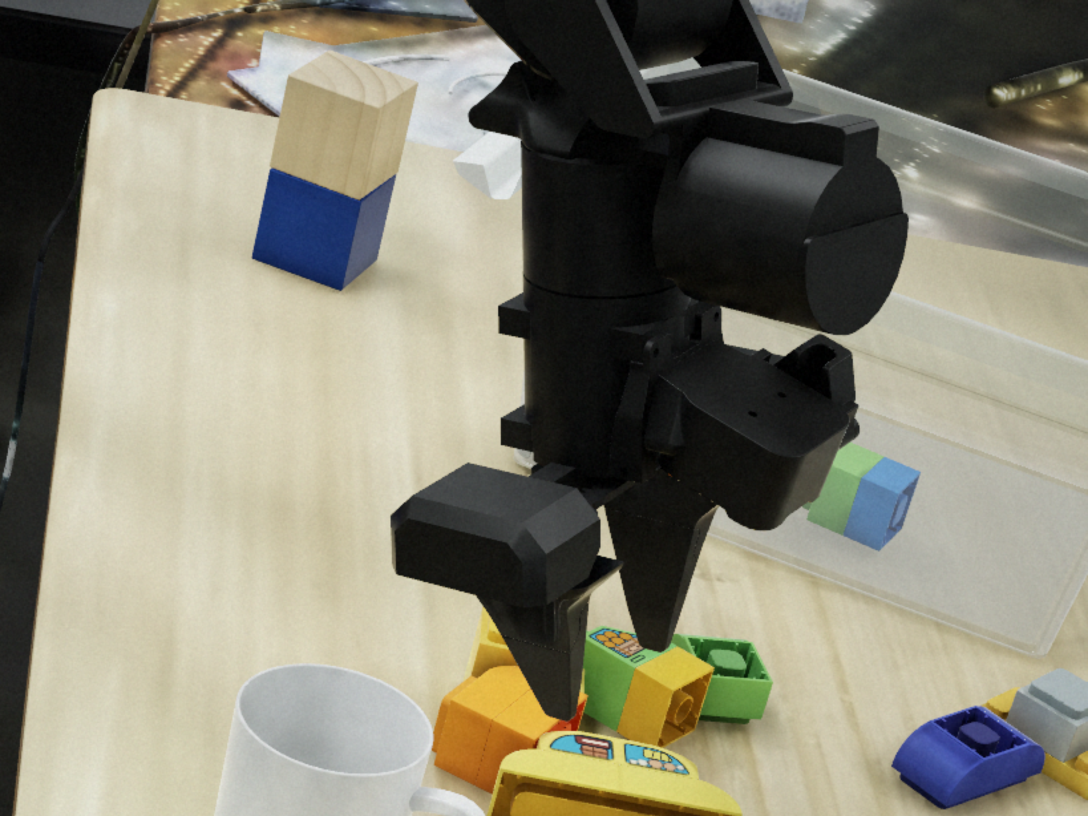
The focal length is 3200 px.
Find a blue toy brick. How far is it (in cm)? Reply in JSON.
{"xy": [1000, 760], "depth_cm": 133.5}
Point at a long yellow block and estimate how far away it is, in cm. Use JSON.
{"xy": [563, 782], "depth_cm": 122.7}
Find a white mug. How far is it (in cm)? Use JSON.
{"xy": [347, 790], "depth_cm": 110.5}
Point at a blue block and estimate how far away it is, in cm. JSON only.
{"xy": [316, 253], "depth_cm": 163.5}
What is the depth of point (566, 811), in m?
1.234
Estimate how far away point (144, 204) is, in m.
1.682
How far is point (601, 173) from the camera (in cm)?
104.3
